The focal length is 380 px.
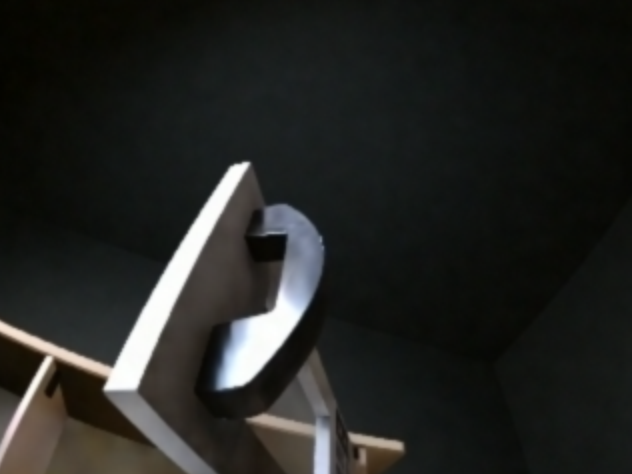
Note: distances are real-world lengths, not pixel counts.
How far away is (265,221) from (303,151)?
1876 millimetres

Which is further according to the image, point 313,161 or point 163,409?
point 313,161

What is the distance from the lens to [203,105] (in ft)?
6.050

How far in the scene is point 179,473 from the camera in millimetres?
309

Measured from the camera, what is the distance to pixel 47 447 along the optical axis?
25.0cm

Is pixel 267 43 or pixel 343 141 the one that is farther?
pixel 343 141

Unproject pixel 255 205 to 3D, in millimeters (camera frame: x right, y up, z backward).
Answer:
(-26, 14, -164)

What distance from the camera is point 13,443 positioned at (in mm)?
186

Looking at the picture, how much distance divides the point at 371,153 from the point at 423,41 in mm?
644

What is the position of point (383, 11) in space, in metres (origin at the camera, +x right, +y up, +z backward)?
(0.300, 1.077, -1.588)

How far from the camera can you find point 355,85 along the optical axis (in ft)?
5.857

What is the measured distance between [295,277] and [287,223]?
0.035m

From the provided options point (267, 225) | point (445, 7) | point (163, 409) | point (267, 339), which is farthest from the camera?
point (445, 7)

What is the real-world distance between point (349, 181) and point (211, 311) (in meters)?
1.986

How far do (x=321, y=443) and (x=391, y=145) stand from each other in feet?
6.129

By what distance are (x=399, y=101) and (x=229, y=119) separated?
85.8 centimetres

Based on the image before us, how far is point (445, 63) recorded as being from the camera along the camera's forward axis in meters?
1.699

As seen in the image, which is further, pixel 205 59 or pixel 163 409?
pixel 205 59

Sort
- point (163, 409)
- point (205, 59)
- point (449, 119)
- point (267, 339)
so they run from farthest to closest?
point (449, 119)
point (205, 59)
point (267, 339)
point (163, 409)

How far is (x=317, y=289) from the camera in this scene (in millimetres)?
106

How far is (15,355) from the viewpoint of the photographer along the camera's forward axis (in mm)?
257

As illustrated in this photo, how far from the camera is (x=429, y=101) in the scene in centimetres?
180.7

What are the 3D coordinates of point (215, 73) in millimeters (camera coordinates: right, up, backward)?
(-502, 824, -1759)
